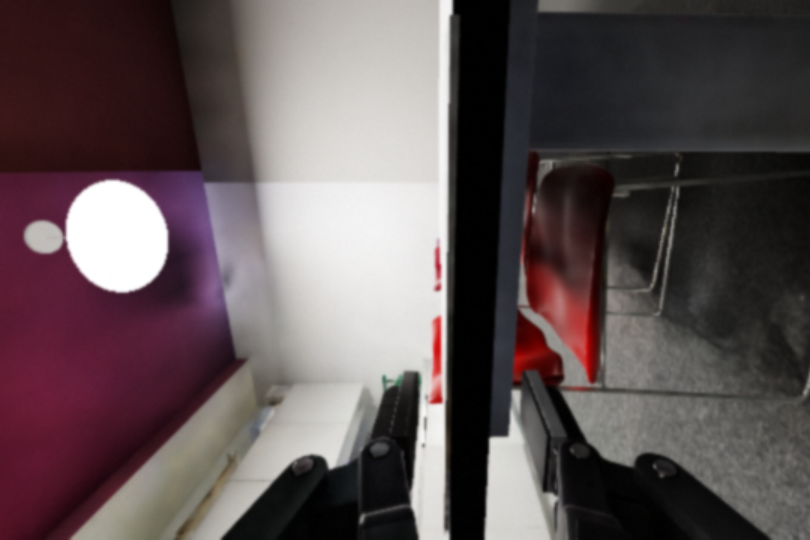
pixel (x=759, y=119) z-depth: 253 millimeters.
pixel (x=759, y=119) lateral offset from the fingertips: 219 millimeters right.
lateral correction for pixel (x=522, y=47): Right.
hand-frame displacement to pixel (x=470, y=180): 3 millimeters right; 84 millimeters up; 61 millimeters forward.
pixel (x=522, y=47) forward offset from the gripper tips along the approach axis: 141 millimeters.
